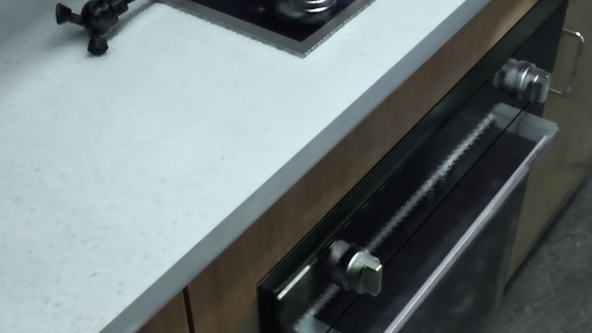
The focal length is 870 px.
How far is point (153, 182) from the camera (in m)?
0.649
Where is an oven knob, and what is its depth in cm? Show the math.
Pixel: (363, 272)
Edge pixels: (356, 292), (368, 251)
Apparent size = √((368 − 356)² + (292 − 251)²) = 43 px
Physical size ≈ 4.3 cm
Distance from the camera = focal length × physical size ÷ apparent size = 870 × 4.3 ÷ 43 = 87.0 cm
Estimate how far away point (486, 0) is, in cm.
86.2
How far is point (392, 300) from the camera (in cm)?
99.6
